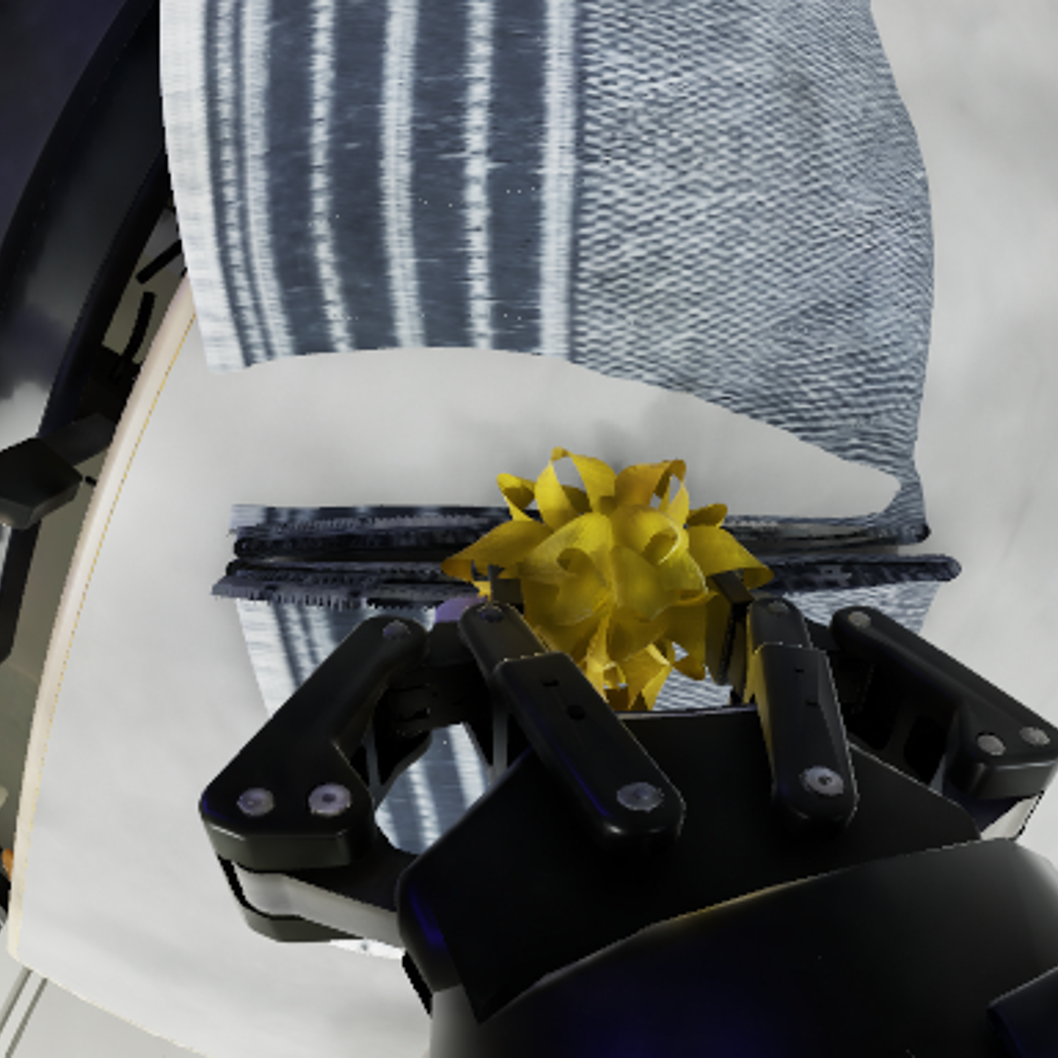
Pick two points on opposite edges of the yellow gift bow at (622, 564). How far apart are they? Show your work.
True span ≈ 6.0 cm
Endpoints: (511, 474), (708, 634)
Span in the image = √((708 - 511)² + (634 - 474)²) = 254 px
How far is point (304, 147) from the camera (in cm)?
13.5
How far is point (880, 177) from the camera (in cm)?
14.2
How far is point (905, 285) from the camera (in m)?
0.15
